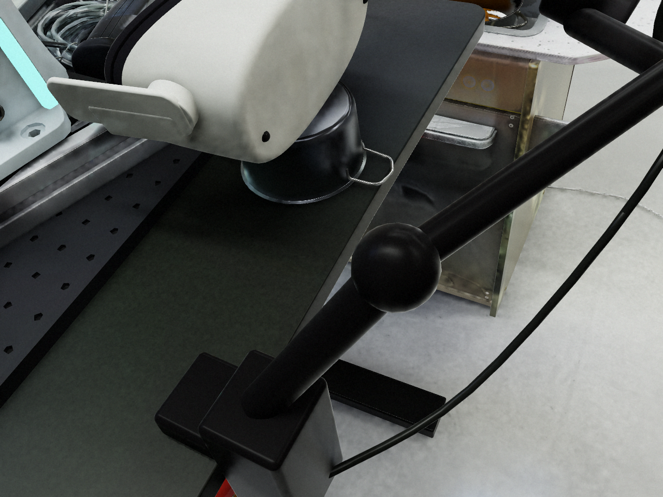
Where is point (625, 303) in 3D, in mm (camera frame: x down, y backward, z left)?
(105, -1184, -559)

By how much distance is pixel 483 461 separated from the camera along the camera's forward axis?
1.016 metres

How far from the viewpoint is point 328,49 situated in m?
0.385

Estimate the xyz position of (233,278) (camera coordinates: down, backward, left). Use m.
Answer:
(0.020, -0.402, 0.063)

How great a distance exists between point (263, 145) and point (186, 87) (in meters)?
0.053

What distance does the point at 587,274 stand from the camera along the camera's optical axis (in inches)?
48.74

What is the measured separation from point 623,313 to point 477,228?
3.500 feet

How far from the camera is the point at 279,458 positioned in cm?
27.4

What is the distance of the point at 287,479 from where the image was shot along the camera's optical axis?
0.287m

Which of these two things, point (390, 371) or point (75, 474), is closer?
point (75, 474)

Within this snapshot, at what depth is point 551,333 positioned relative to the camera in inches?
45.62

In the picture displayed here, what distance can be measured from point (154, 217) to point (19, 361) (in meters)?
0.129

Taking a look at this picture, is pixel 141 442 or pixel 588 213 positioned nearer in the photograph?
pixel 141 442

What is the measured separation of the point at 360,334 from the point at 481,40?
2.164 feet

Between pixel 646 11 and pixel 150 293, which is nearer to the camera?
pixel 150 293

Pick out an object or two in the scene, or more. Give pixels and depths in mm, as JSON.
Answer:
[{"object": "white vr headset", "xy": [235, 70], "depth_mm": 314}]

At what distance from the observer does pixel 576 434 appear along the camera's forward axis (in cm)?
103.0

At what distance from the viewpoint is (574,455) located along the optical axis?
100.7cm
